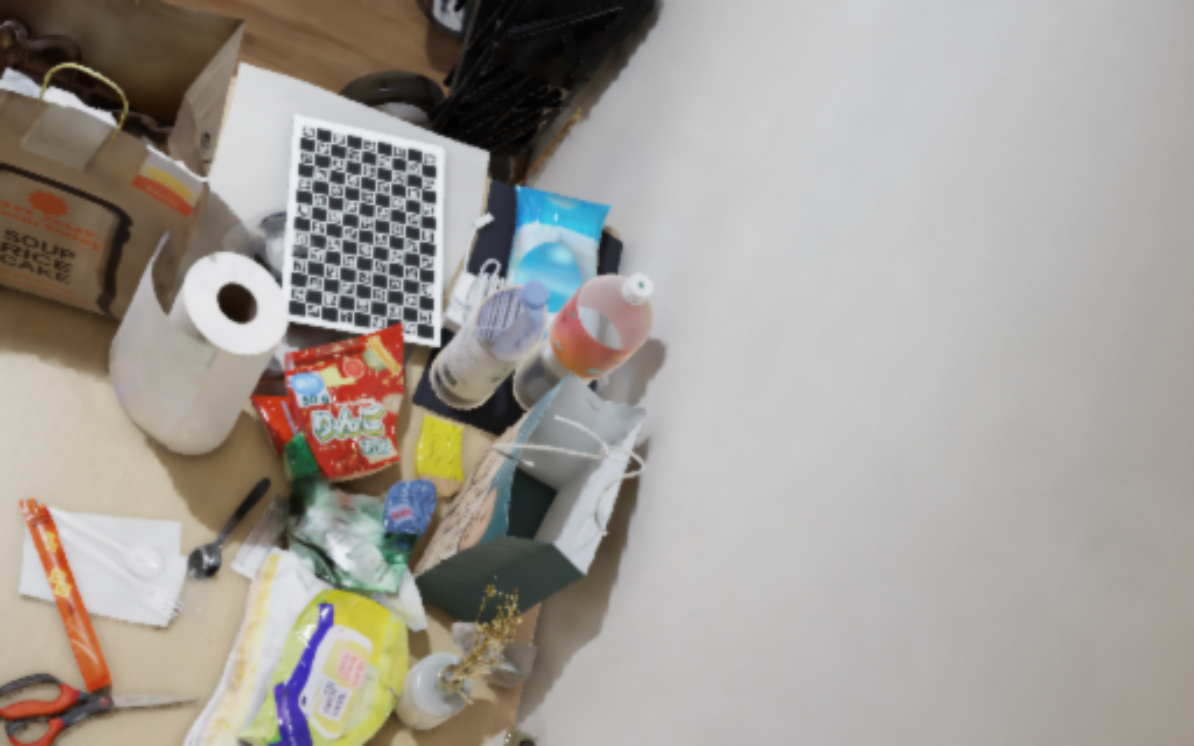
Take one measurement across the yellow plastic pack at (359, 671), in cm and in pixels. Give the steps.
Physical span ≈ 13.9 cm
Edge pixels: (289, 633), (400, 694)
Span in the image = √((400 - 289)² + (694 - 633)²) = 127 px
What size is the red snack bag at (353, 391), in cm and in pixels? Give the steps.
Physical span ≈ 15.9 cm
Edge pixels: (340, 340), (375, 470)
Span in the image = √((375 - 340)² + (470 - 340)²) = 135 px
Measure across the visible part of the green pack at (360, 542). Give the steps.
Physical span ≈ 14.6 cm
Edge pixels: (287, 518), (408, 559)
Span in the image = √((408 - 287)² + (559 - 518)²) = 128 px
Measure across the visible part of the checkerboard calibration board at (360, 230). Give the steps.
Physical span ≈ 19.9 cm
Edge pixels: (286, 225), (442, 236)
Span in the image = √((442 - 286)² + (236 - 225)²) = 156 px
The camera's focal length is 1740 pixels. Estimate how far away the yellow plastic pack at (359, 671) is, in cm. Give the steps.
Depth = focal length · physical span / span in the image = 1740 · 13.9 / 127 = 190.4 cm
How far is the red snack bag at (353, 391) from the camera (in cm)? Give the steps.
Depth = focal length · physical span / span in the image = 1740 · 15.9 / 135 = 204.9 cm
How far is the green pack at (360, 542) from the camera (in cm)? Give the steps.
Depth = focal length · physical span / span in the image = 1740 · 14.6 / 128 = 198.5 cm
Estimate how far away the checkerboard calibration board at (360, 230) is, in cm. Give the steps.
Depth = focal length · physical span / span in the image = 1740 · 19.9 / 156 = 222.0 cm
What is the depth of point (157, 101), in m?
1.956
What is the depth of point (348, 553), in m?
1.948
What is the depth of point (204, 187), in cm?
168.9
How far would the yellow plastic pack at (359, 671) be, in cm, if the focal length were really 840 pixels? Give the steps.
Depth = focal length · physical span / span in the image = 840 · 13.9 / 127 = 91.9 cm
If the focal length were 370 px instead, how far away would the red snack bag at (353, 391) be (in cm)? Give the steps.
Depth = focal length · physical span / span in the image = 370 · 15.9 / 135 = 43.6 cm
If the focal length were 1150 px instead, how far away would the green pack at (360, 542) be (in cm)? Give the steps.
Depth = focal length · physical span / span in the image = 1150 · 14.6 / 128 = 131.2 cm
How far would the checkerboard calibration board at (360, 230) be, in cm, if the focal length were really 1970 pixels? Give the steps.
Depth = focal length · physical span / span in the image = 1970 · 19.9 / 156 = 251.3 cm
